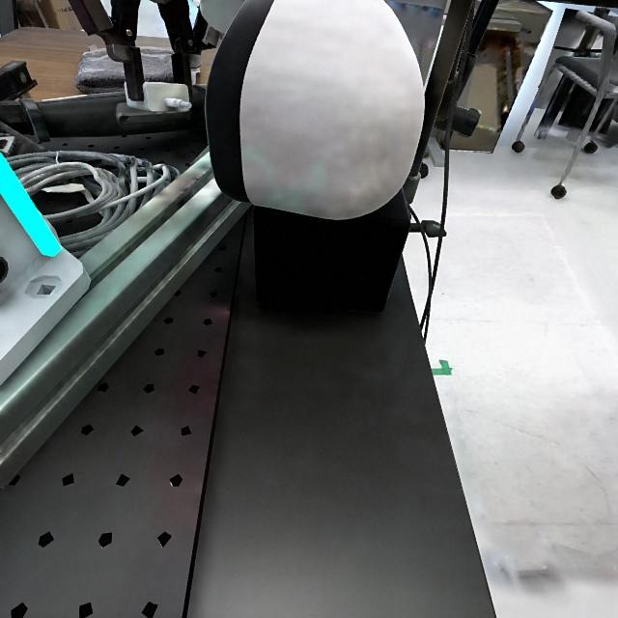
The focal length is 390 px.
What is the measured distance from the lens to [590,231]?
1721mm

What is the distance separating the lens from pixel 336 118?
0.160 meters

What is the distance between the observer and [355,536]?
191 millimetres

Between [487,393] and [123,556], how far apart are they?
113.2cm

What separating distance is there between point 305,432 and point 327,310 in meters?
0.095

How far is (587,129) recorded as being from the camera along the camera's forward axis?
1704 mm

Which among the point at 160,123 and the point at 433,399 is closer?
the point at 433,399

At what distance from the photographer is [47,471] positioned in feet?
0.622

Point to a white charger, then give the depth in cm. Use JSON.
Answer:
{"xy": [172, 98], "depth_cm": 32.4}

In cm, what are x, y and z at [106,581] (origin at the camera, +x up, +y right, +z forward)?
(-11.3, -8.4, 16.3)

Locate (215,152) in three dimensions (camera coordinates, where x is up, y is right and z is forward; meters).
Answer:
(0.072, -0.043, 0.181)

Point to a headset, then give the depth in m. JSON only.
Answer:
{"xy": [340, 99], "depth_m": 0.157}

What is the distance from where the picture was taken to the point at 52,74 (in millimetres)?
662

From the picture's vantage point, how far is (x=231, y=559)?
181mm

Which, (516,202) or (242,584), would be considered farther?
(516,202)

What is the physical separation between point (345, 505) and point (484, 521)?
0.880 m

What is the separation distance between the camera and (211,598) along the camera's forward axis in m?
0.171

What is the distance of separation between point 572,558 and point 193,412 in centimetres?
102.5
